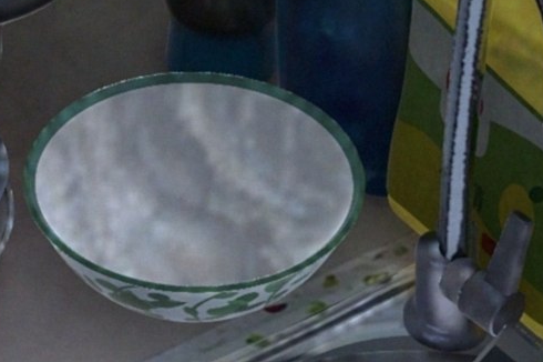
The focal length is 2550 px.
Question: Does the white bowl seen at (186, 237) measure less than 0.088 meters from side to side?
Answer: No

Question: distance camera the white bowl seen at (186, 237)
Tell me briefly.
Answer: About 1.46 meters.

Question: Compute the depth of the grey tap handle seen at (499, 299) in camera coordinates. Tell me briefly.
Answer: About 1.36 meters from the camera.

Question: How far away from the viewer does the silver tap seen at (439, 303) sit? Answer in a sentence.
Answer: It's 1.40 meters away.

